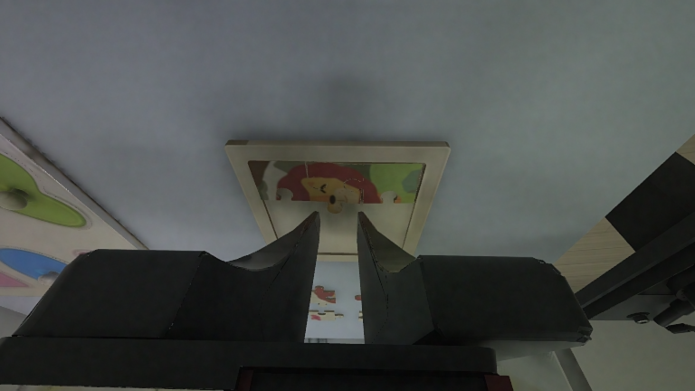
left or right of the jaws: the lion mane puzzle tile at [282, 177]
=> Hmm, left.
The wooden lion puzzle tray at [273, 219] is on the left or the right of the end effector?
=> Left, judging by the image.
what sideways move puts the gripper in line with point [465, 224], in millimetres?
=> My estimate is 85 mm to the right.
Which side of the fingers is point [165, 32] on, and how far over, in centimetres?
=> 6.1 cm to the left, approximately.
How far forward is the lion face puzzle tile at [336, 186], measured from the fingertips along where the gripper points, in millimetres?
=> 6 mm.
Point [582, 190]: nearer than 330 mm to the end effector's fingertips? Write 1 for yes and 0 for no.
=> 1
